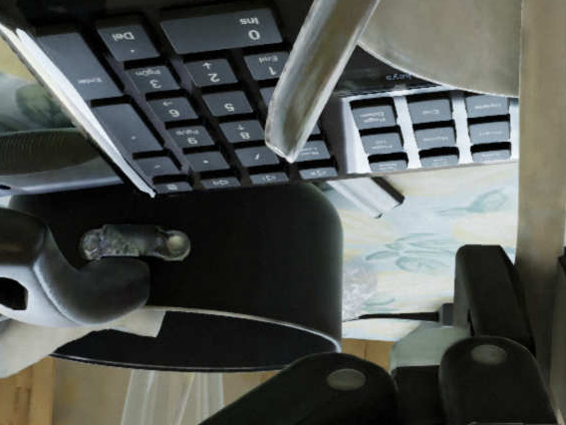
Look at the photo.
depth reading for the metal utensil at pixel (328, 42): 14.6 cm.
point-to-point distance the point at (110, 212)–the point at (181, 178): 9.4 cm.
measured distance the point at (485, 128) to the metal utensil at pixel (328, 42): 20.7 cm.
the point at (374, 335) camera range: 96.2 cm.
